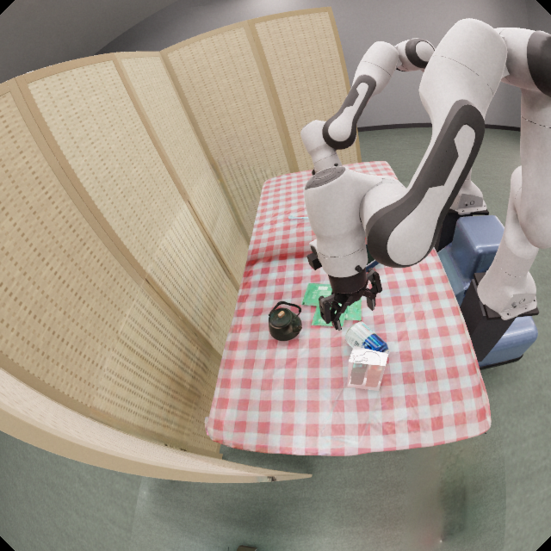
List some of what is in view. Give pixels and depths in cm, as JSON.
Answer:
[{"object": "clear package", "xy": [370, 378], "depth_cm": 50.4}, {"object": "black teapot", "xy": [294, 325], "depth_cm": 70.2}]

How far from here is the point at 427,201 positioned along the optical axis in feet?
0.895

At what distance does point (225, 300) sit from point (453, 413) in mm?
1227

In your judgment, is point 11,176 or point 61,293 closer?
point 11,176

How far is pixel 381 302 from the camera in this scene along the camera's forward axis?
0.722m

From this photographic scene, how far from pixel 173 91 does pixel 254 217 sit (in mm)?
1048

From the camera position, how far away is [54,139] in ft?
1.513

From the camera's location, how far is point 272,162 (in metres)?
1.616

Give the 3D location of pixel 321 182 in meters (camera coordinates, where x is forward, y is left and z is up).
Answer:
(0.360, -0.067, 0.134)

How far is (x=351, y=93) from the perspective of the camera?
599 mm

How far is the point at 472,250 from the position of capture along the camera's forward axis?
2.405ft

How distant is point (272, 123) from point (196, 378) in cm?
148.4

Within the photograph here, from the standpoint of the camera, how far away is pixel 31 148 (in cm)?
39.7

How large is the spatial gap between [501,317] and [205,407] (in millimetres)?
1230

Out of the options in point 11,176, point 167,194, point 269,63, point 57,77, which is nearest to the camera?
point 11,176

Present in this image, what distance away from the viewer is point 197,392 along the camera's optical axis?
1.059 m

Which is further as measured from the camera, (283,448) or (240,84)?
(240,84)

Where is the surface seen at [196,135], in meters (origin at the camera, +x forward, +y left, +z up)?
(1.378, 0.477, 0.846)
